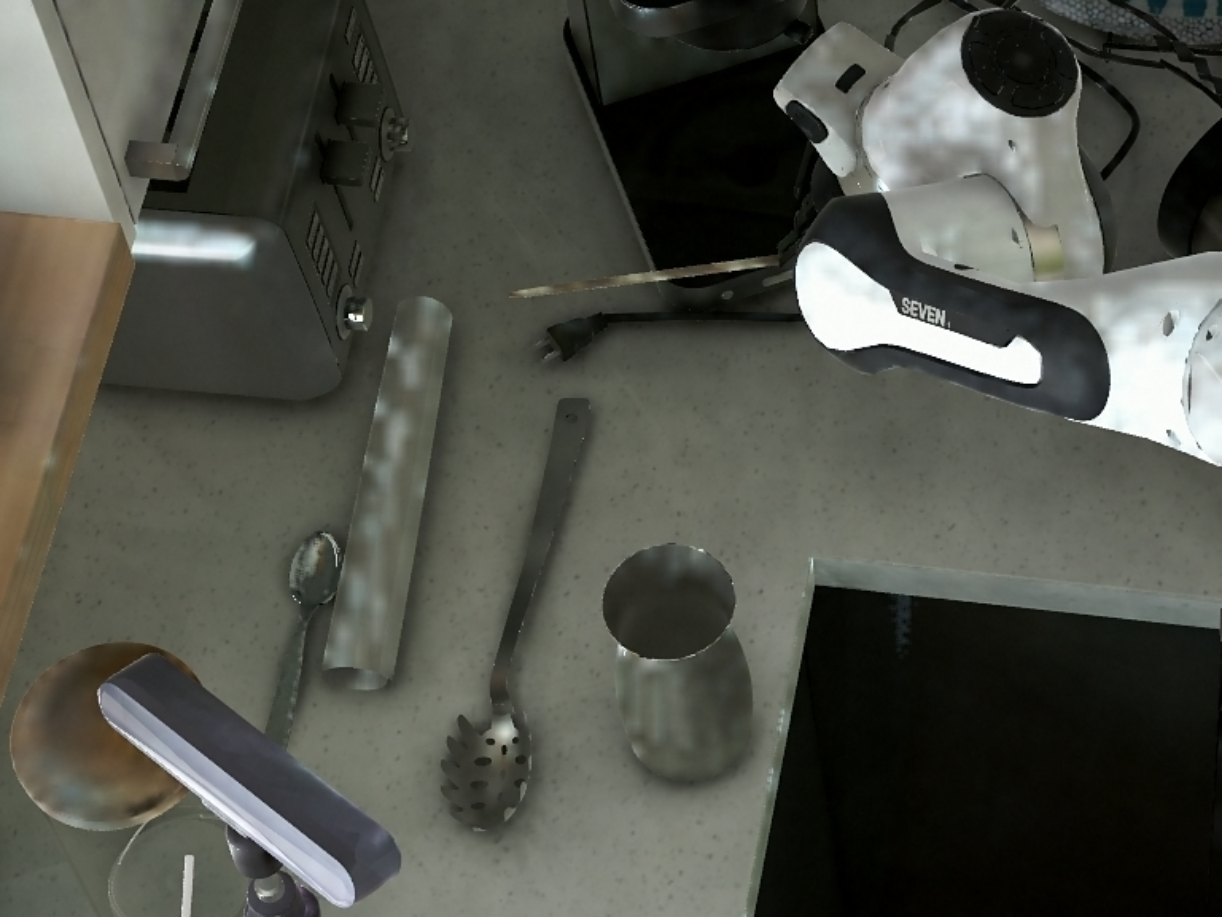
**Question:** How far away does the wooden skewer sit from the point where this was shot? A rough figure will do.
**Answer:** Around 2.4 meters

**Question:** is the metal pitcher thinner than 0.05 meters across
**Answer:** Nope

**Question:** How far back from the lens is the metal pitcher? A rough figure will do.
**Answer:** Around 2.3 meters

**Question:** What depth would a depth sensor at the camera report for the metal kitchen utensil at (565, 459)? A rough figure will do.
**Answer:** Around 2.5 meters

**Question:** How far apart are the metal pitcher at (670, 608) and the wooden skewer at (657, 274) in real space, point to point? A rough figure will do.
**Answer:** Around 0.2 meters

